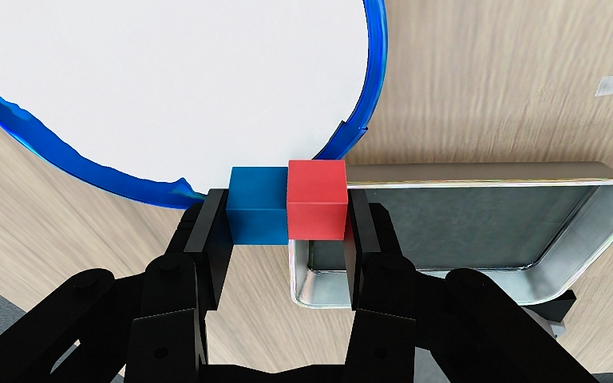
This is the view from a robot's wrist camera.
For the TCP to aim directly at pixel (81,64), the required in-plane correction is 84 mm to the left and 41 mm up.
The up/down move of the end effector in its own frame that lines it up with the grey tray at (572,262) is 97 mm down.
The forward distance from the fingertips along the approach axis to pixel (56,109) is 39 mm.
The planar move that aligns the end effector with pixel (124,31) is 64 mm to the left and 53 mm up.
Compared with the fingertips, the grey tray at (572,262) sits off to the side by 183 mm to the right.
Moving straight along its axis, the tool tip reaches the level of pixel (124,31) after 51 mm.
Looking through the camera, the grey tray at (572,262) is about 270 mm away.
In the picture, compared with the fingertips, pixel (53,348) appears lower.
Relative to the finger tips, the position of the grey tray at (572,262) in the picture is lower.
